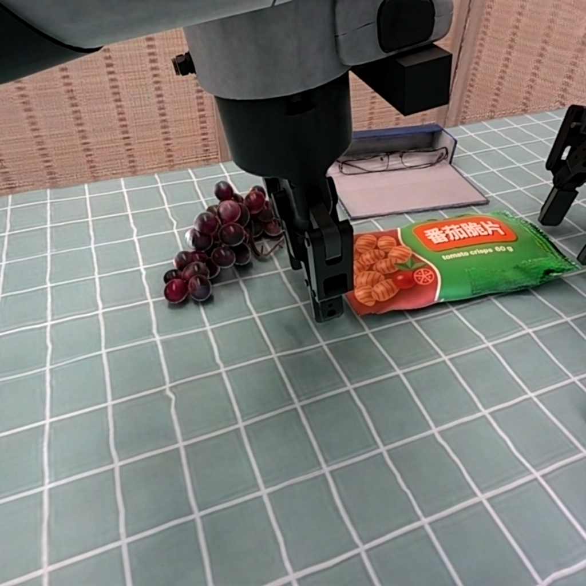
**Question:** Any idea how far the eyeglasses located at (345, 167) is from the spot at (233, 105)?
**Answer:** around 32.4 cm

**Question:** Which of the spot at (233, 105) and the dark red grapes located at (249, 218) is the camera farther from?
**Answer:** the dark red grapes located at (249, 218)

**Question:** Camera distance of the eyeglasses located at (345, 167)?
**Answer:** around 54.7 cm

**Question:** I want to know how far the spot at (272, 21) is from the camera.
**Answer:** around 20.0 cm

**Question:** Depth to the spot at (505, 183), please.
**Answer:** around 54.5 cm

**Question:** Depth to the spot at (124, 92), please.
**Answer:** around 73.7 cm

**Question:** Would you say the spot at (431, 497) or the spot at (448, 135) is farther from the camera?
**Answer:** the spot at (448, 135)

